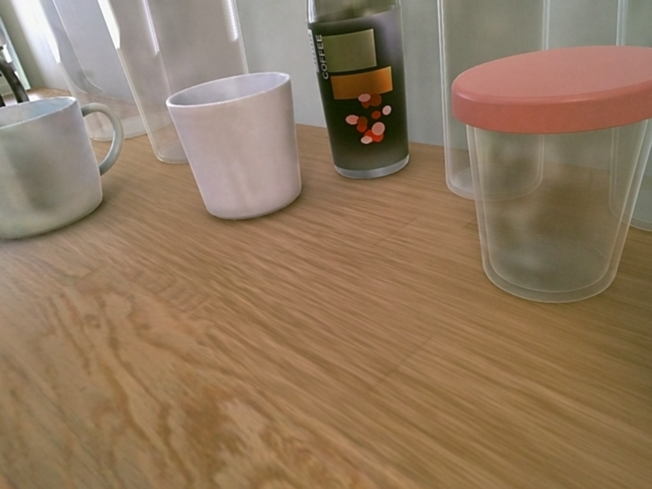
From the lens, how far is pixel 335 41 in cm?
33.1

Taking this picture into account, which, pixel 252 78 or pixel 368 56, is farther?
pixel 252 78

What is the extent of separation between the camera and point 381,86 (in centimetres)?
34.4

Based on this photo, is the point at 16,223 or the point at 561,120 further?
the point at 16,223

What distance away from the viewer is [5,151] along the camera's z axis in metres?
0.344

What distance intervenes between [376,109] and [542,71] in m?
0.161

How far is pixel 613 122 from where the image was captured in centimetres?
16.8

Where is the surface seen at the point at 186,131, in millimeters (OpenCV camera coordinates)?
(-88, -71, 324)

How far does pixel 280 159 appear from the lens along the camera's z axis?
1.109 feet

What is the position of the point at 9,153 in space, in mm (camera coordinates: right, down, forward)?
(-212, -61, 346)

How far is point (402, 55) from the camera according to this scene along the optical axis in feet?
1.149

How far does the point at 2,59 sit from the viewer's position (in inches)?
19.16

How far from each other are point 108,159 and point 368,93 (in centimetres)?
23.4

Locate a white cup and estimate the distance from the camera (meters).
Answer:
(256,164), 0.329 meters

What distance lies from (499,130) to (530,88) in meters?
0.018

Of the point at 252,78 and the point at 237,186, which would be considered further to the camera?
the point at 252,78

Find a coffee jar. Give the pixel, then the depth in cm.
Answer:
[339,28], 32.6 cm

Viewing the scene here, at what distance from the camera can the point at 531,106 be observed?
17.3 centimetres

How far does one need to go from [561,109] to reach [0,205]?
0.362m
